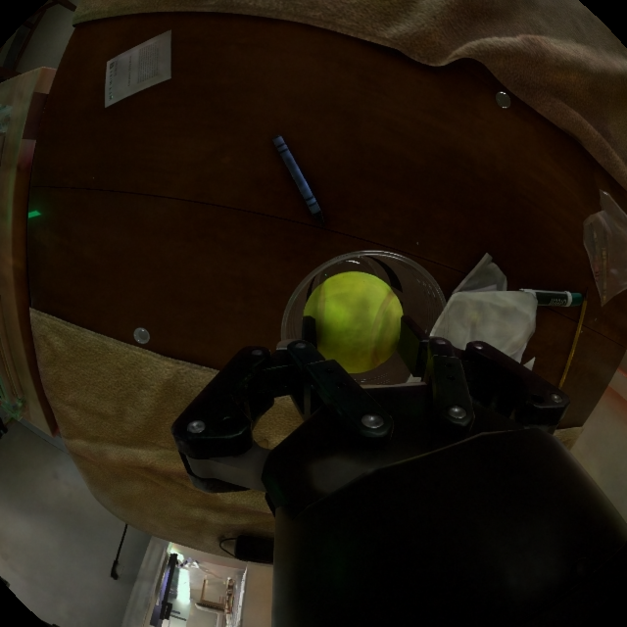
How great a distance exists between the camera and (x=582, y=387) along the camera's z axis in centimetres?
32.9

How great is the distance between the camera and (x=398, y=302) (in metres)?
0.16

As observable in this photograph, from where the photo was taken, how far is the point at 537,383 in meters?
0.08

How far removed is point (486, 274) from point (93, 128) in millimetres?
435

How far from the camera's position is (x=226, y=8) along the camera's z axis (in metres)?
0.14

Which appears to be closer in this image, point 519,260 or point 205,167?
point 205,167

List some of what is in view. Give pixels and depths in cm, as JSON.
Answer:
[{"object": "small white printed packet", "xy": [124, 72], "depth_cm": 16.3}, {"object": "thin yellow stick", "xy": [569, 360], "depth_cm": 29.5}, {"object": "blue crayon", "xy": [303, 188], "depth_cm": 21.8}]

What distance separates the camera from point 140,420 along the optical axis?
0.994 ft

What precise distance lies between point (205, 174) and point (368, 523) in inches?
10.23

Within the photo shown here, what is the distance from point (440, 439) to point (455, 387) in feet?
0.07

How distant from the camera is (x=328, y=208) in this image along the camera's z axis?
0.23 metres

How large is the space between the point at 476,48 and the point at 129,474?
2.387 ft

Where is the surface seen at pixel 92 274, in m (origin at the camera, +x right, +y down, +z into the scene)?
(-0.244, -0.043, 0.244)

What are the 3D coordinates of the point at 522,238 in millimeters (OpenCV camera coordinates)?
(225, -81, 239)

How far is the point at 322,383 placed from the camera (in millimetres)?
87

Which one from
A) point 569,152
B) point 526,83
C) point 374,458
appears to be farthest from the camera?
point 569,152

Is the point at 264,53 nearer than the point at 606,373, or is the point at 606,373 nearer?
the point at 264,53

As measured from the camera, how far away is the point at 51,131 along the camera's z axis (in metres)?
0.18
